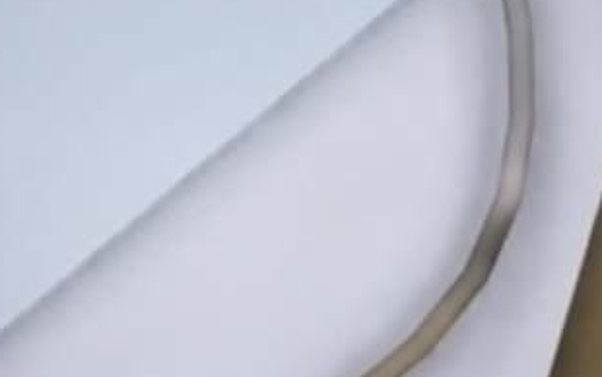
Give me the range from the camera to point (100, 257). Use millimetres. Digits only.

355

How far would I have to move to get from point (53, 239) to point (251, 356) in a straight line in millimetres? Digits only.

27

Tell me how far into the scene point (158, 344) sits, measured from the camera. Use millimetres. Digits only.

349

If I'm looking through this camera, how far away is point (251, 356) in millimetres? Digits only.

348

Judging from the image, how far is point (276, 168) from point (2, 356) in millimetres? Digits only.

40

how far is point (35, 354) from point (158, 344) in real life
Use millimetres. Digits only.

14

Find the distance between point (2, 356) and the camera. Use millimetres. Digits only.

348

